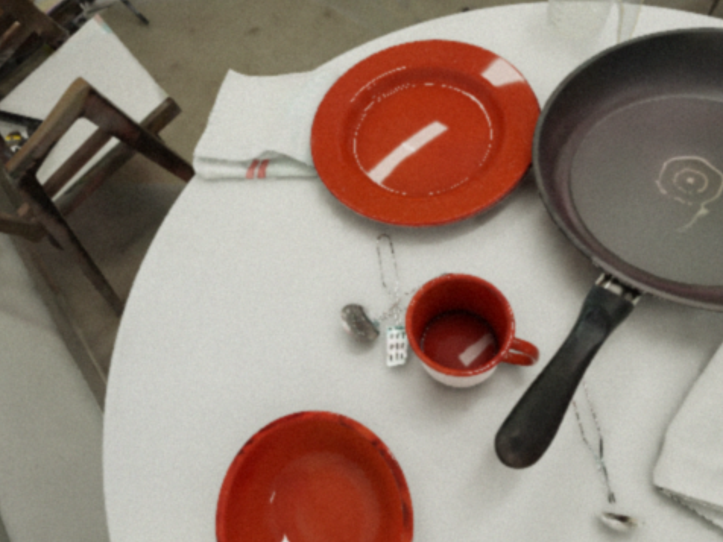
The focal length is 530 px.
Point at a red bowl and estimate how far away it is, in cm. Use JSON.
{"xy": [289, 519], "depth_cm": 48.7}
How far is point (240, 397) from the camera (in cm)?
55.1
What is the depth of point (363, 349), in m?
0.544
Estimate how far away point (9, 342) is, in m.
1.139
